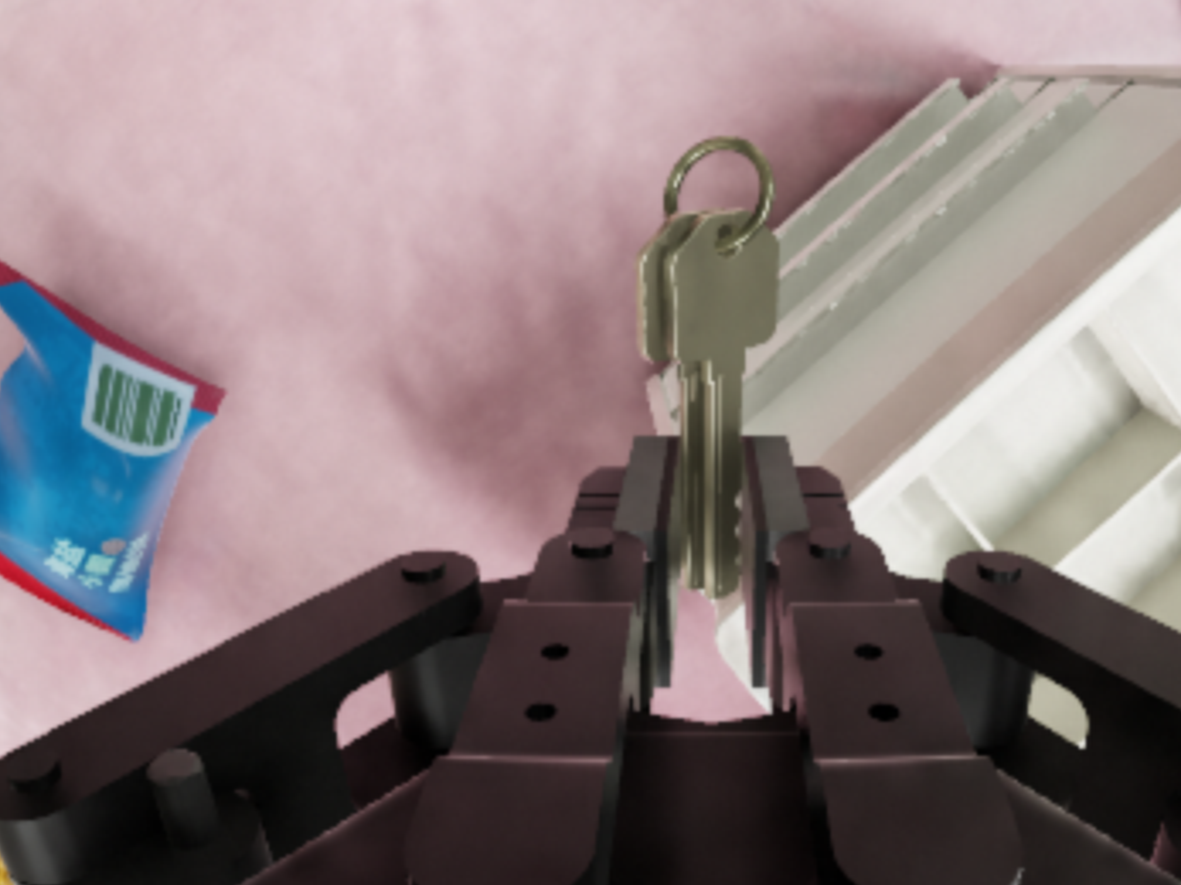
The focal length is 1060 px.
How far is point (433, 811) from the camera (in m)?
0.065
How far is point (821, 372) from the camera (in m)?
0.320
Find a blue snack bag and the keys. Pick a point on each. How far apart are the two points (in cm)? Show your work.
Blue snack bag: pixel (83, 413), depth ≈ 37.5 cm
Keys: pixel (713, 250), depth ≈ 14.1 cm
Offset in the image plane ≈ 25.1 cm
Depth offset = 37.5 − 14.1 = 23.4 cm
Straight-line distance = √(offset in the image plane² + depth offset²) = √(25.1² + 23.4²) = 34.3 cm
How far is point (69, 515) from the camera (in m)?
0.385
